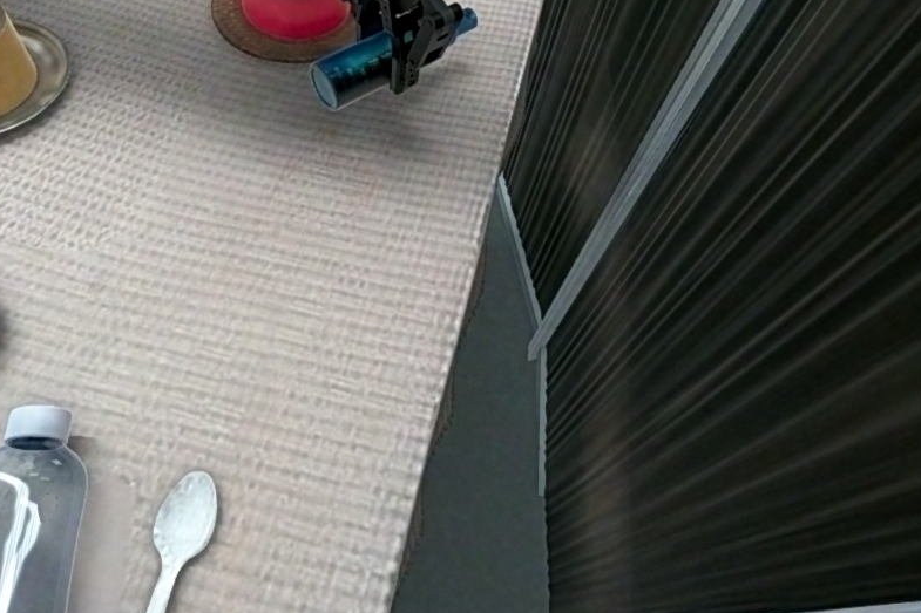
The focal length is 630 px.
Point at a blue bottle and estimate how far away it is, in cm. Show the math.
Position in the image: (371, 75)
Opposite edges: (345, 48), (368, 94)
Span in pixels = sqrt((368 - 345)^2 + (94 - 48)^2) = 51 px
Actual span: about 3.9 cm
Distance = focal length * actual span / span in pixels = 630 * 3.9 / 51 = 48.2 cm
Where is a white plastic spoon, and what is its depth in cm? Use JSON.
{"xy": [189, 511], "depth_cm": 36.5}
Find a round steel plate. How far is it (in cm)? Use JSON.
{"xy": [55, 79], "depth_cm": 52.9}
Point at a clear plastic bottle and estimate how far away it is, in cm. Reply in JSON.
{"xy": [40, 498], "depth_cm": 31.7}
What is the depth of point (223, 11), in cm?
59.0
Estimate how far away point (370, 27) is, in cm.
50.5
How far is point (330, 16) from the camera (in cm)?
57.4
